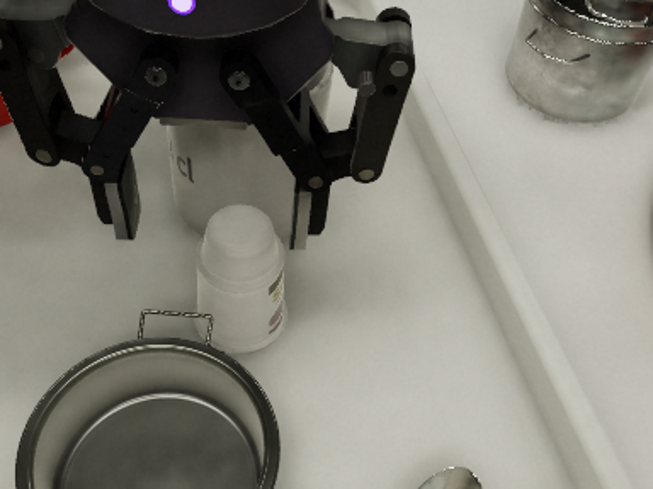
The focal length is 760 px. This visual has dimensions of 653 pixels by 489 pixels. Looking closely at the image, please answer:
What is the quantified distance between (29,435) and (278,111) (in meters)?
0.158

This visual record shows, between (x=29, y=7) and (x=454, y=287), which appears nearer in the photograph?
(x=29, y=7)

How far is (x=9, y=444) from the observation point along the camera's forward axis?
12.80 inches

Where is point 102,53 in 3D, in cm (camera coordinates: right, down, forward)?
(-7.0, -6.0, 23.6)

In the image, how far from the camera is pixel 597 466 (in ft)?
1.033

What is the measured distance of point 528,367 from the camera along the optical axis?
35.7cm

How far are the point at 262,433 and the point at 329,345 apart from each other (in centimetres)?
7.9

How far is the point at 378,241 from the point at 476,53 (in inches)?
7.60

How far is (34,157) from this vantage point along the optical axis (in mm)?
269

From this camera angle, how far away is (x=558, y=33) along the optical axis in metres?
0.448

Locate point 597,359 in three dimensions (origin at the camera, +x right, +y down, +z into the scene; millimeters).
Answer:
(136, 58, 381)

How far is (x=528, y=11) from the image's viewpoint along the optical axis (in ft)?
1.534

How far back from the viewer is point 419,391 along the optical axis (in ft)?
1.173

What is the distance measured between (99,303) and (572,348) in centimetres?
23.8

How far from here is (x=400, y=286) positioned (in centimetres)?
39.5

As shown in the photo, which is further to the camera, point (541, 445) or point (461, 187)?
point (461, 187)

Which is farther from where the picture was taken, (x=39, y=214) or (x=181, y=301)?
(x=39, y=214)

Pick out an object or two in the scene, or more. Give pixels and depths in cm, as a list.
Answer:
- silver pot (580, 70): 45.6 cm
- white container (250, 299): 33.2 cm
